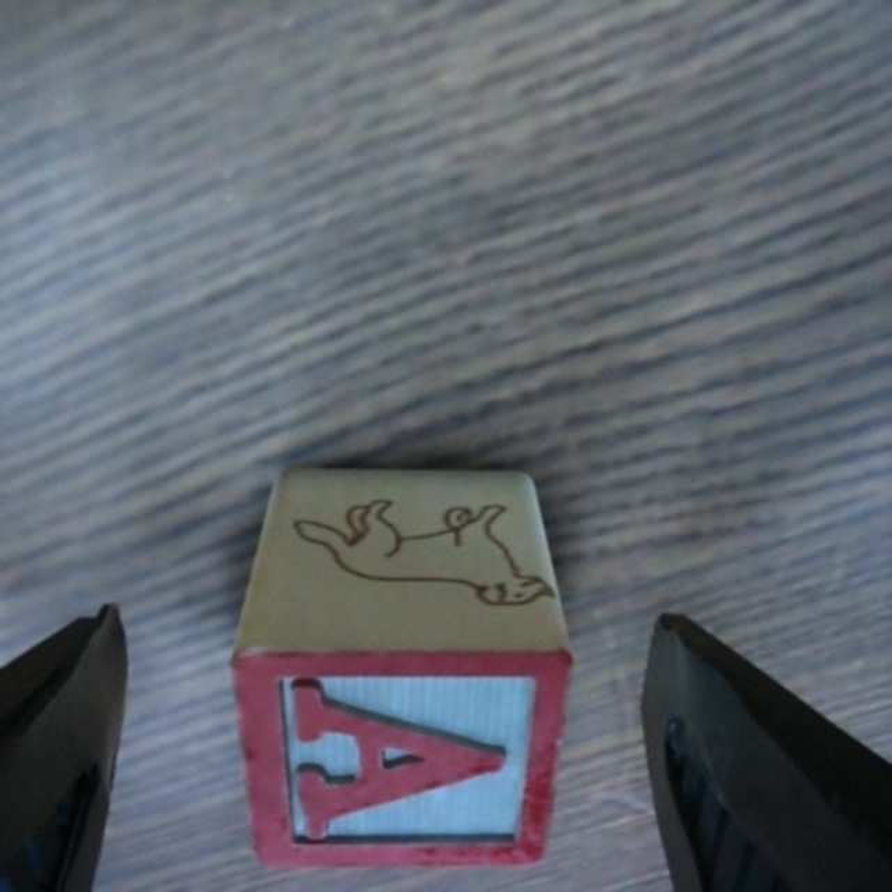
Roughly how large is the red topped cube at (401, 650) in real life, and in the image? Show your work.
Real span ≈ 4.1 cm
Endpoints: (401, 470), (401, 866)
Apparent span = 866 - 470 = 396 px
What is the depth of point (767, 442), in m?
0.102
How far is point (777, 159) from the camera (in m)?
0.086
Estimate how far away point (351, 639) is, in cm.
7.7
